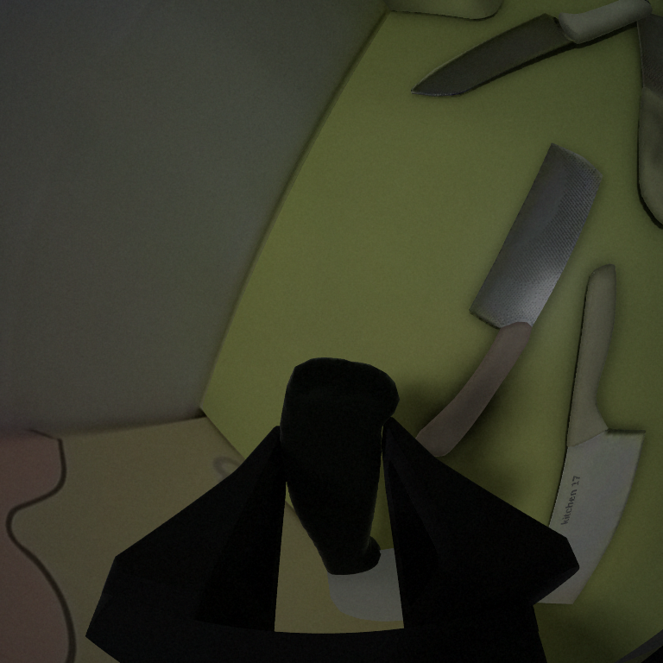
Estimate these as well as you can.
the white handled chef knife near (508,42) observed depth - 183 mm
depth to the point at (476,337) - 231 mm
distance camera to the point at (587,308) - 175 mm
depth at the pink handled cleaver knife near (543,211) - 194 mm
